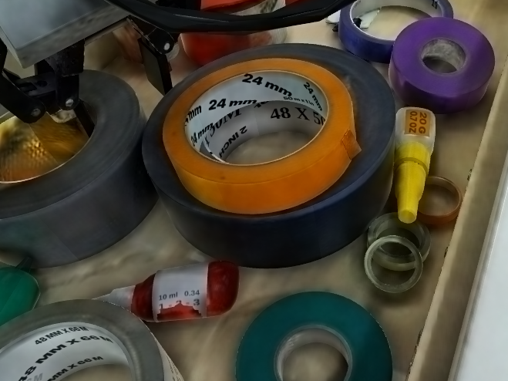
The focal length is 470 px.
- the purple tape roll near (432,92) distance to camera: 32.0 centimeters
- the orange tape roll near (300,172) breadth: 9.6 centimeters
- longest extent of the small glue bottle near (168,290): 5.6 centimeters
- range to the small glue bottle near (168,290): 23.6 centimeters
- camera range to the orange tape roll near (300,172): 22.1 centimeters
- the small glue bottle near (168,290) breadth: 2.7 centimeters
